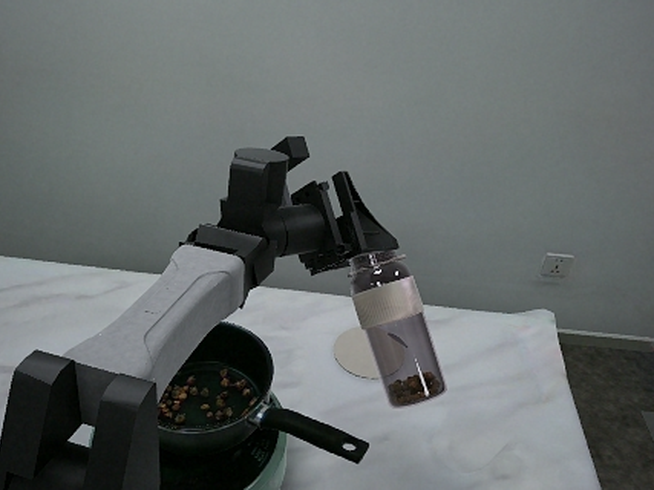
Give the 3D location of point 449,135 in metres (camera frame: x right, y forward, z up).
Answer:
(0.357, 1.758, 0.319)

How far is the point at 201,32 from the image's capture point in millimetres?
1646

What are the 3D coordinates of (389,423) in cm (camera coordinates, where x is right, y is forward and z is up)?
(9.9, 94.7, -27.9)

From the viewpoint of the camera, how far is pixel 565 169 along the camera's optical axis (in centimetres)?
179.0

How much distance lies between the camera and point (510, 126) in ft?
5.667

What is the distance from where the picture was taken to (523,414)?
3.211 ft

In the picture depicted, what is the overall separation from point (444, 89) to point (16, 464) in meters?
1.506

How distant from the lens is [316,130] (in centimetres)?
178.4

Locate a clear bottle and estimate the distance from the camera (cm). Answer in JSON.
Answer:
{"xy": [398, 346], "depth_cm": 71.8}

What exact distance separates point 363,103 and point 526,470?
1.127m

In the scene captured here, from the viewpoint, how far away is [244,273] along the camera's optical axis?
0.561 m

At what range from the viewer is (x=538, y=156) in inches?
69.87

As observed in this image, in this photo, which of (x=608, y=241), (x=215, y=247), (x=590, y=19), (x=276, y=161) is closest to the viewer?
(x=215, y=247)

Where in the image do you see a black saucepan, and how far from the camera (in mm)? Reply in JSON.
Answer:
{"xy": [248, 362], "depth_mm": 888}

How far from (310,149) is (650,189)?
1.029 m

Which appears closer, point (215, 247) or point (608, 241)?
point (215, 247)

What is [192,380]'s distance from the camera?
871 mm

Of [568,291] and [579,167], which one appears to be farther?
[568,291]

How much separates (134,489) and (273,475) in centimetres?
40.9
